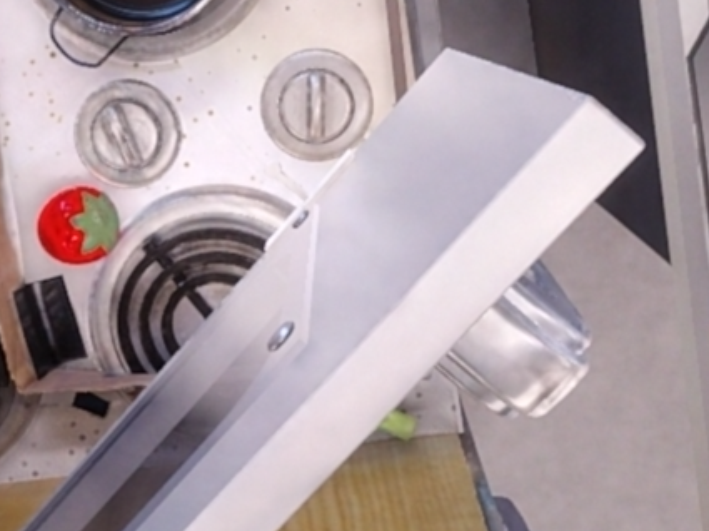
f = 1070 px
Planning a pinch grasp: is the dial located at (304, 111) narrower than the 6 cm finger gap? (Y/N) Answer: Y
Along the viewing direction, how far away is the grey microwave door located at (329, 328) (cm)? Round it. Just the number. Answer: 15
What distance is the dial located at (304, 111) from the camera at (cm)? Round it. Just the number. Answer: 51
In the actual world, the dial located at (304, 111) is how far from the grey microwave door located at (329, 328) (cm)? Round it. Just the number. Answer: 37
